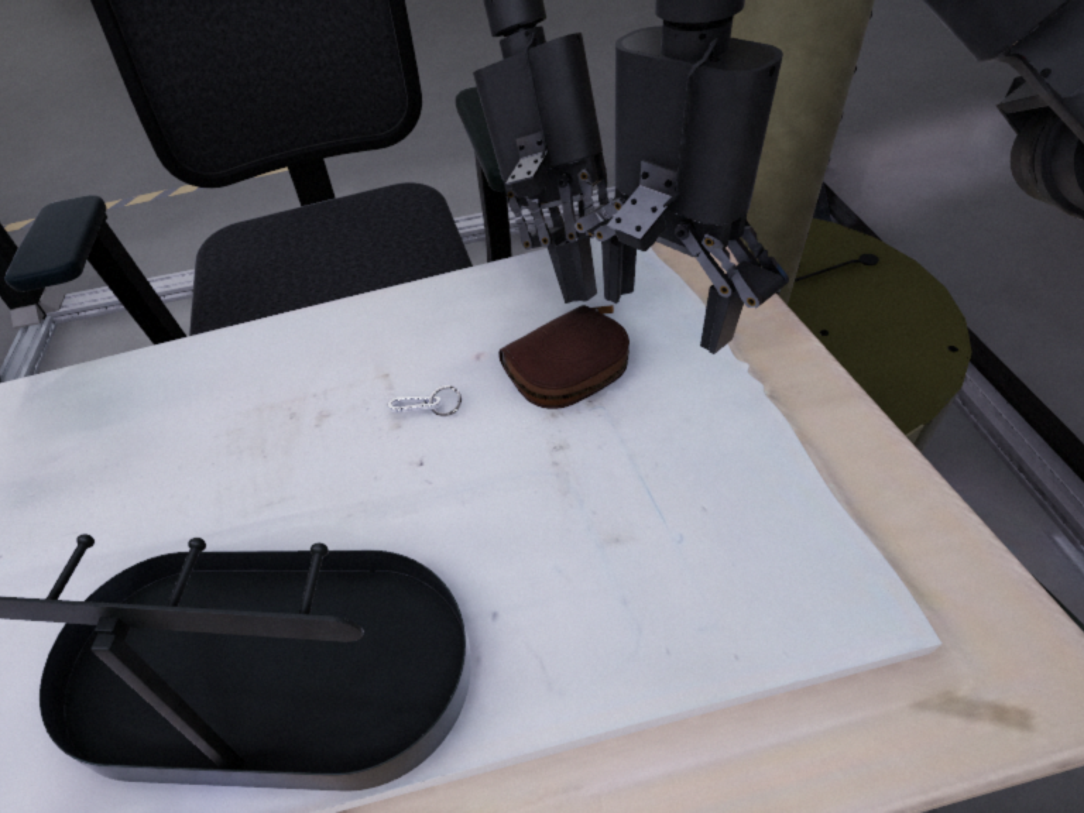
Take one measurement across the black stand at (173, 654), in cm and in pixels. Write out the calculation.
Physical size ≈ 16.5 cm
Opposite edges: (168, 783), (178, 551)
Size in the image = sqrt((178 - 168)^2 + (783 - 551)^2) = 232 px
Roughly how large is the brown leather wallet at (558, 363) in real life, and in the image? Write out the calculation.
Physical size ≈ 11.5 cm
Opposite edges: (515, 386), (626, 330)
Size in the image = sqrt((626 - 515)^2 + (386 - 330)^2) = 124 px
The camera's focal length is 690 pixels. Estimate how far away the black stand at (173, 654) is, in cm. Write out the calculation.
Depth = focal length * physical size / size in the image = 690 * 16.5 / 232 = 49.1 cm
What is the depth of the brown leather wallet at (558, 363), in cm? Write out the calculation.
Depth = focal length * physical size / size in the image = 690 * 11.5 / 124 = 64.0 cm
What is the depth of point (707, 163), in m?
0.406
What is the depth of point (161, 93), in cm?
113.0
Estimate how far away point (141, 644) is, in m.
0.513
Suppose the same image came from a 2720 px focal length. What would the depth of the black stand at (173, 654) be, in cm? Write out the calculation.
Depth = focal length * physical size / size in the image = 2720 * 16.5 / 232 = 193.4 cm
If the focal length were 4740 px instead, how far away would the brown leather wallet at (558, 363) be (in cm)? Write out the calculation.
Depth = focal length * physical size / size in the image = 4740 * 11.5 / 124 = 439.6 cm
